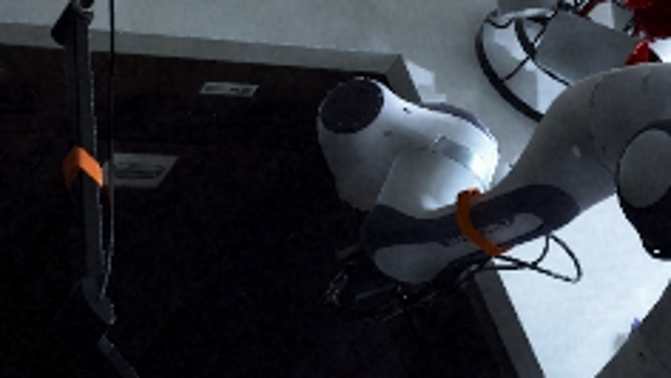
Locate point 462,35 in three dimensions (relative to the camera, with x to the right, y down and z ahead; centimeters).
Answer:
(15.8, -19.2, 292.2)

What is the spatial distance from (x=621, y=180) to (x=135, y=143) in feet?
3.097

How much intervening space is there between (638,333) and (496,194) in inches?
9.69

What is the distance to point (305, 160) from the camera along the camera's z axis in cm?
296.7

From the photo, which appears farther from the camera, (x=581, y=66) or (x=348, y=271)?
(x=581, y=66)

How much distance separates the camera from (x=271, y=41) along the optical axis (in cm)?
272.5

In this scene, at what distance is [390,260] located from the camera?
2.288m

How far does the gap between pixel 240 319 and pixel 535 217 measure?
985 millimetres

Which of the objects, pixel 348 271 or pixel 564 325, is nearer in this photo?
pixel 348 271

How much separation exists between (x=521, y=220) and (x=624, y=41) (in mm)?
607

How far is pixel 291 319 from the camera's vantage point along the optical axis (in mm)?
3006

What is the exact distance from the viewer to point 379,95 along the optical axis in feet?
7.617

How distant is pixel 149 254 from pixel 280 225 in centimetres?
17.4

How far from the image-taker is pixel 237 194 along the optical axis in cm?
298.1

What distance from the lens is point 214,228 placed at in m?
3.030

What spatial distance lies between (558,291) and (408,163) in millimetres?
458

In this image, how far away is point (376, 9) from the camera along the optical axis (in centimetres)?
286.5

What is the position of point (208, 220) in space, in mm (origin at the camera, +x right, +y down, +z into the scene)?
(-163, 40, 3008)

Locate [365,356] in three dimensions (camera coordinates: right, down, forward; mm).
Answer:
(37, 207, 2876)

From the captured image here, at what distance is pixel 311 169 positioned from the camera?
2.974 metres
